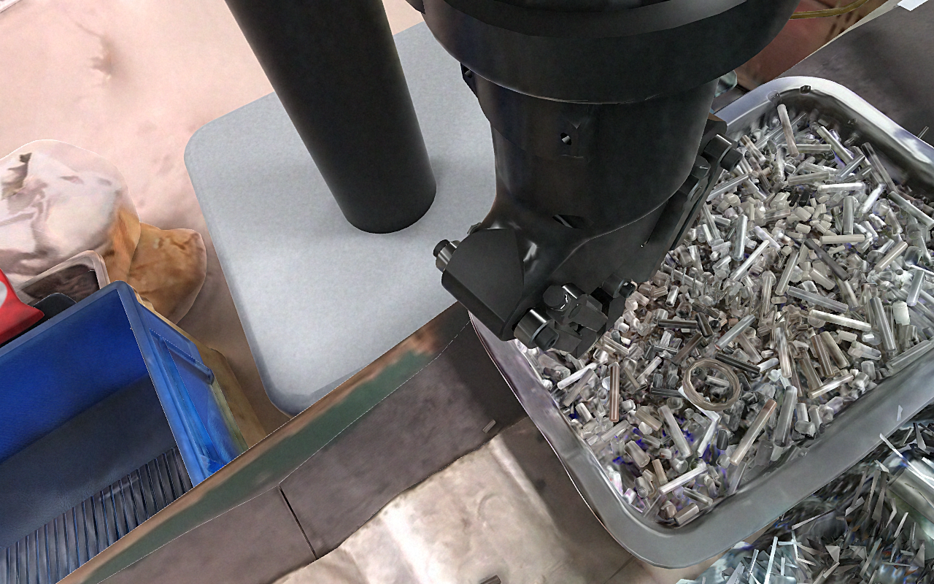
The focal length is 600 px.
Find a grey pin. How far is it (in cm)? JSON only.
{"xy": [668, 420], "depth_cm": 27.6}
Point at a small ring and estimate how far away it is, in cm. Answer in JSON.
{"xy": [733, 380], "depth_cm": 28.1}
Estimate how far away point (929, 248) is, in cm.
31.6
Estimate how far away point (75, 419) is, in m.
0.721
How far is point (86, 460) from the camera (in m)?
0.694
